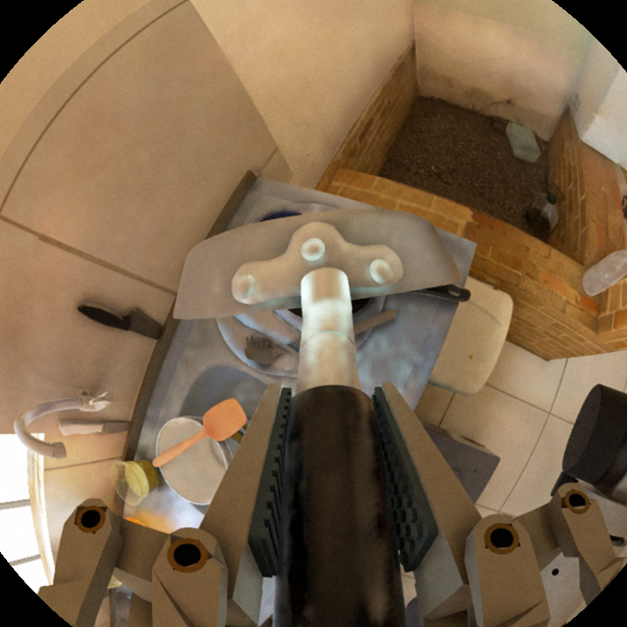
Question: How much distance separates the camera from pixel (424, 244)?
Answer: 6.7 in.

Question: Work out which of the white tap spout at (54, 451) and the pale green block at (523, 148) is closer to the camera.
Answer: The white tap spout.

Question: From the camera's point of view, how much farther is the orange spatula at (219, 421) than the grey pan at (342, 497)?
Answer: 15.3 in.

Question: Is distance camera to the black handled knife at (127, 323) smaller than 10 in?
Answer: Nope.

